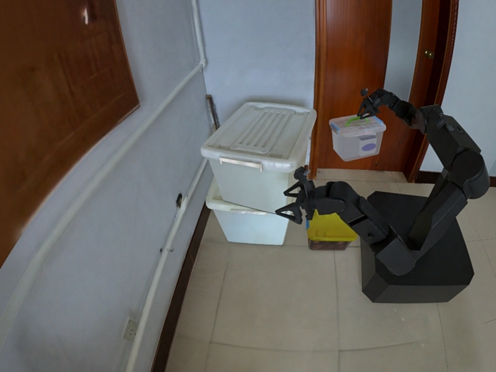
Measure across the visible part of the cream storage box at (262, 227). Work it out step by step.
Real size ≈ 35.2 cm
Opposite edges: (220, 225), (286, 229)
Size in the image = √((286 − 220)² + (229 − 225)²) = 66 px
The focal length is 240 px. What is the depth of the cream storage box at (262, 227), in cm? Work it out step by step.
Distance from the camera = focal length × real size ÷ size in the image = 240 × 35.2 ÷ 66 = 128.0 cm
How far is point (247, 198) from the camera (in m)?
1.018
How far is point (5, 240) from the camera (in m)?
0.274
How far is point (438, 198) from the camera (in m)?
0.573
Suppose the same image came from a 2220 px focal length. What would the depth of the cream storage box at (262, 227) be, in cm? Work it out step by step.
Distance from the camera = focal length × real size ÷ size in the image = 2220 × 35.2 ÷ 66 = 1184.0 cm
